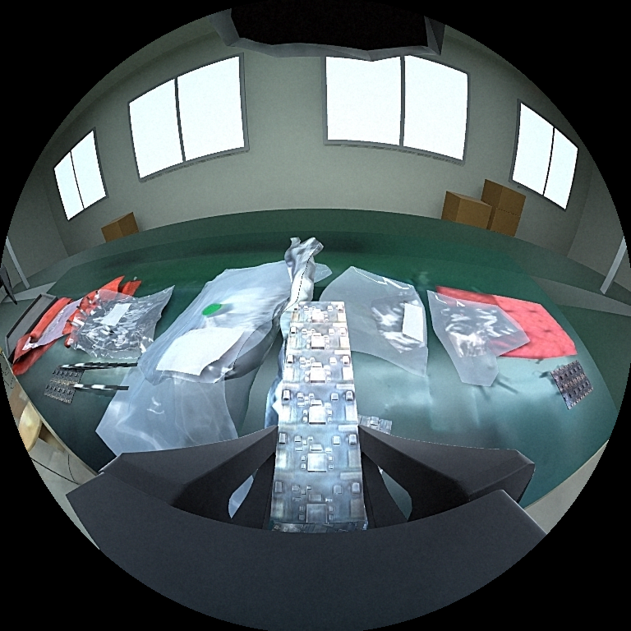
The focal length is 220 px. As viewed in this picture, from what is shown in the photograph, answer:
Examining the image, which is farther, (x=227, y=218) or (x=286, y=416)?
(x=227, y=218)

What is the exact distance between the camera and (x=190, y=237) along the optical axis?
57.6cm

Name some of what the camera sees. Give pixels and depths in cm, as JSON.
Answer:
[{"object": "clear bag", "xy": [393, 319], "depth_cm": 28.0}]

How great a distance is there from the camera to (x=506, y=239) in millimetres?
606

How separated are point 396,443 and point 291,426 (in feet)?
0.17

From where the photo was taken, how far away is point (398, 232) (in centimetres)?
53.7

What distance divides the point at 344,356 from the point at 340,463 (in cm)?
5.7

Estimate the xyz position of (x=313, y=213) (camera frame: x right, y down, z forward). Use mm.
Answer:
(-7, -333, 663)

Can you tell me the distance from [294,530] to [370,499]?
123mm

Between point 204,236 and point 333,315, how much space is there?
0.59 m

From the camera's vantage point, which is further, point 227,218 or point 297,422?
point 227,218

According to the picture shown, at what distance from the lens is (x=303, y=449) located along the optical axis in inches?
3.21

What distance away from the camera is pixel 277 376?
4.78 inches

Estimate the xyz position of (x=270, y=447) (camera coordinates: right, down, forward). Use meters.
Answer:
(-0.017, 0.050, 0.072)

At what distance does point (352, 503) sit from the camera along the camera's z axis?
2.48 inches

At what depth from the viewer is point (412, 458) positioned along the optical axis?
38 millimetres

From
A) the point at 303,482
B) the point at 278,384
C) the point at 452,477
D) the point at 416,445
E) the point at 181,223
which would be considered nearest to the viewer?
the point at 452,477

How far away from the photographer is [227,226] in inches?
24.23
